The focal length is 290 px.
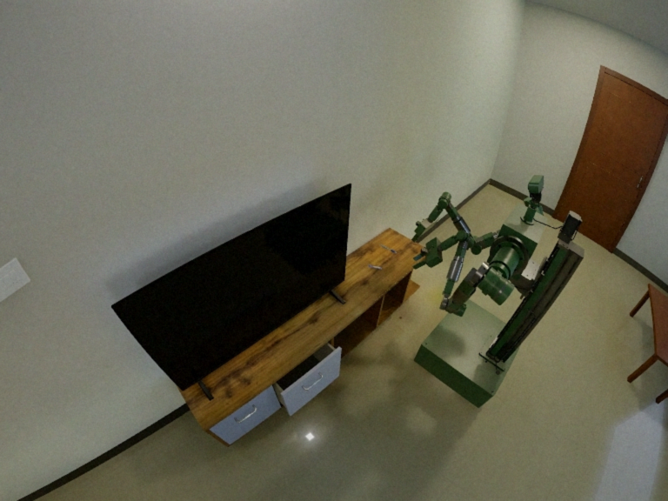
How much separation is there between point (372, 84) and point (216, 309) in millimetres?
1156

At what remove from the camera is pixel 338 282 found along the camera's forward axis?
1482 mm

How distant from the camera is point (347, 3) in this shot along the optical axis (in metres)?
0.827

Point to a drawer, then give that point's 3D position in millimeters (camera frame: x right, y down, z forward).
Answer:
(235, 422), at (-428, 746, 1047)

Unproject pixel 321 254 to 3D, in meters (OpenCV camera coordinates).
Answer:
(-0.054, 0.017, 1.244)

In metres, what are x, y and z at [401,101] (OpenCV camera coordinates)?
(0.361, -0.799, 1.373)

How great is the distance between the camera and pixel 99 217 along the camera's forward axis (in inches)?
25.13

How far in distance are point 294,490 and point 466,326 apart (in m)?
1.324

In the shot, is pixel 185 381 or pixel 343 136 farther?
pixel 343 136

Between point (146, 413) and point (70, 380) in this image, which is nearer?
point (70, 380)

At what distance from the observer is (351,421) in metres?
1.367

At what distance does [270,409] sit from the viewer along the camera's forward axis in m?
1.223

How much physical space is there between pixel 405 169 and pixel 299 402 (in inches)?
58.34

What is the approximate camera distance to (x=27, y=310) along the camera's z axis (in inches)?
20.44

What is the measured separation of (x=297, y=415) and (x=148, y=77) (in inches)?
63.67

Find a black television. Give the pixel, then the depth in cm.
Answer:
(260, 264), 99.9 cm

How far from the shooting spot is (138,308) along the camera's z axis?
0.694 metres

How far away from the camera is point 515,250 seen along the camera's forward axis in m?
0.932
